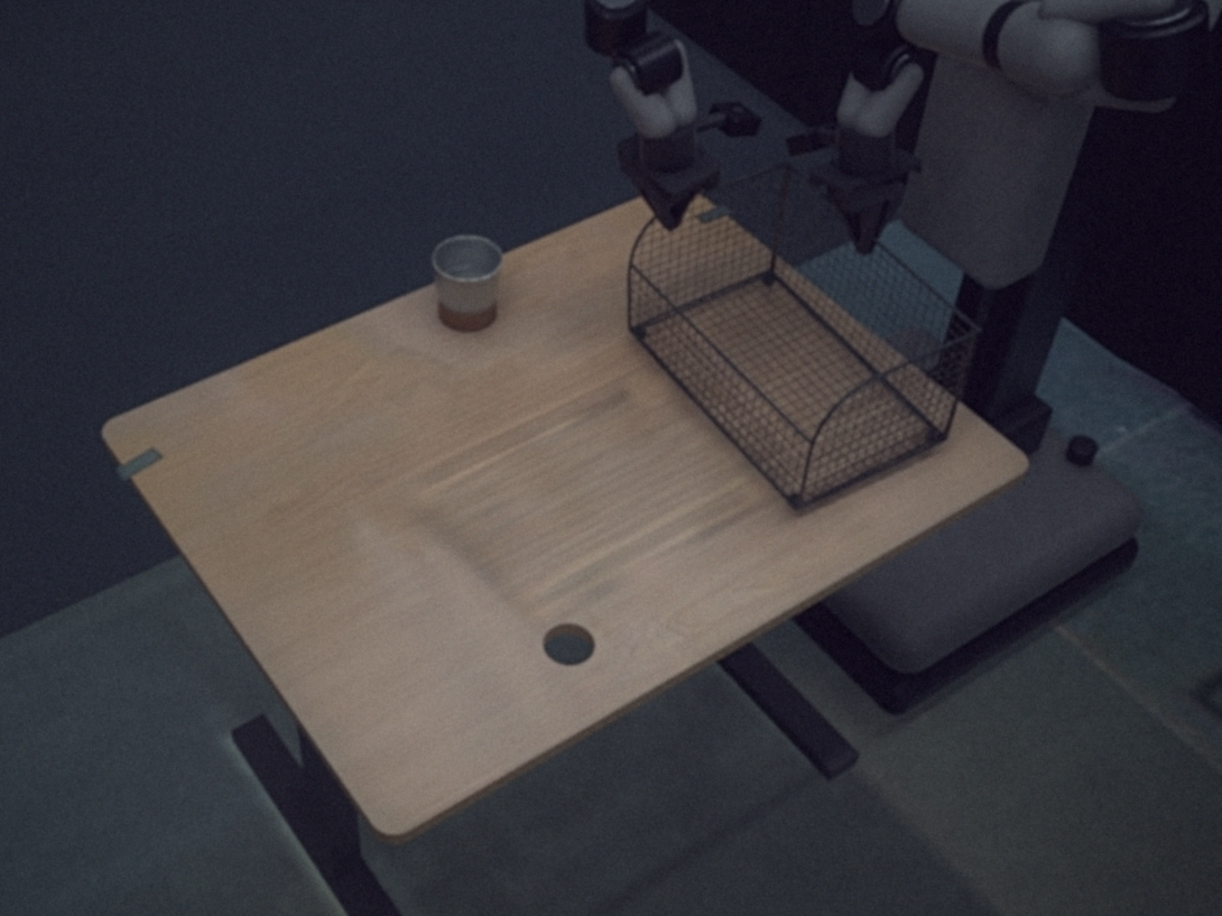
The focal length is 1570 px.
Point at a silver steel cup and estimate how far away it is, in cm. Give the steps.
Location: (462, 308)
Opposite edges: (468, 235), (468, 332)
Size in pixels = 332 − 235 = 97 px
Real size ≈ 11.1 cm
Distance = focal length × real size / size in pixels = 1570 × 11.1 / 97 = 179.7 cm
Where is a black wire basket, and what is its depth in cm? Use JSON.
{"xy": [768, 280], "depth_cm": 182.7}
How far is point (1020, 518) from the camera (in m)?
2.145
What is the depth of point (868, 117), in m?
1.562
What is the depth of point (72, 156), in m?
3.003
